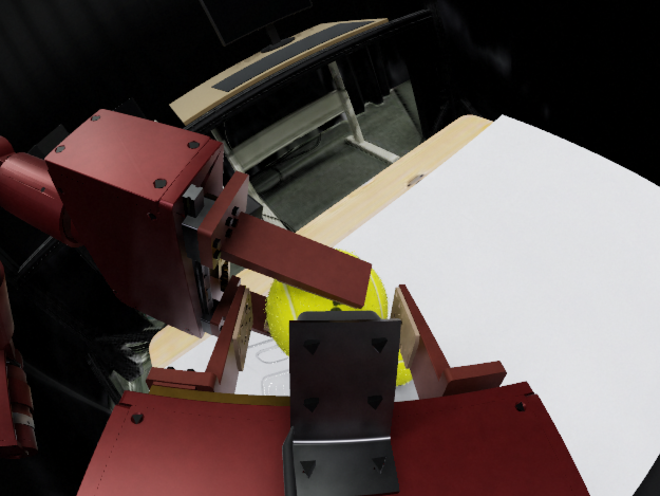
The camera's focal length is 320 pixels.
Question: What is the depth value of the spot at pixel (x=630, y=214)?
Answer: about 32.1 centimeters

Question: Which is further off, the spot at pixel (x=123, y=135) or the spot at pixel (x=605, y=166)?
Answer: the spot at pixel (x=605, y=166)

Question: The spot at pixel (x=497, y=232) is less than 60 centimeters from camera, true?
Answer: yes

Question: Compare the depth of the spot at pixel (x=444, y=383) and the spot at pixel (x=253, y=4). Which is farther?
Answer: the spot at pixel (x=253, y=4)

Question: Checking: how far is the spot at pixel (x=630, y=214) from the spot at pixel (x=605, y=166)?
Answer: about 10.9 centimeters

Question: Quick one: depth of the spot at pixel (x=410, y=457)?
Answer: about 7.3 centimeters

